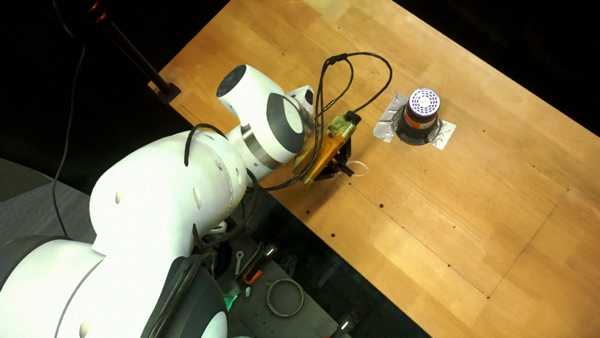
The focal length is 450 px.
- camera-to-tape roll at (x=303, y=300) distance: 102 centimeters
- distance camera to the point at (x=423, y=222): 103 centimeters
- distance between the tape roll at (x=303, y=300) and the point at (x=301, y=297): 2 centimeters
- the point at (x=88, y=80) depth: 110 centimeters
- distance camera to the point at (x=393, y=152): 108 centimeters
- the point at (x=169, y=122) depth estimate: 149 centimeters
- depth at the point at (x=301, y=297): 104 centimeters
- the point at (x=582, y=290) depth from viewpoint: 96 centimeters
